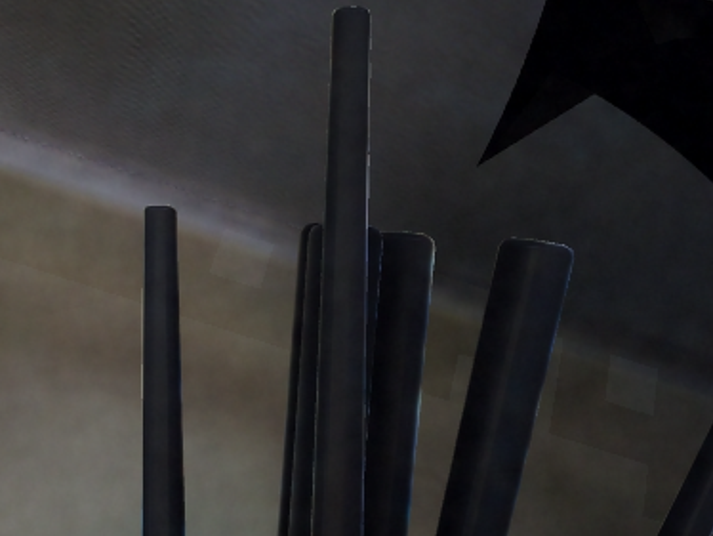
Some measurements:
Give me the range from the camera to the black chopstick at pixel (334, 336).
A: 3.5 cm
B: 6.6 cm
B: 6.6 cm
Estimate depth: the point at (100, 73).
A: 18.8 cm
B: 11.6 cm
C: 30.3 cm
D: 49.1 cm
A: 18.8 cm
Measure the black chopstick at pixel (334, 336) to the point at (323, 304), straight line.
0.3 cm
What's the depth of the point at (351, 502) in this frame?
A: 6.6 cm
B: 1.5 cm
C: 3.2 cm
A: 6.6 cm
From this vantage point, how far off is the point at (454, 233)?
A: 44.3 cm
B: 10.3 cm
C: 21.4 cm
C: 21.4 cm
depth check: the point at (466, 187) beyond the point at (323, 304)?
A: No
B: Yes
B: Yes
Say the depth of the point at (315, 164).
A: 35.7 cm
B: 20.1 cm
B: 20.1 cm
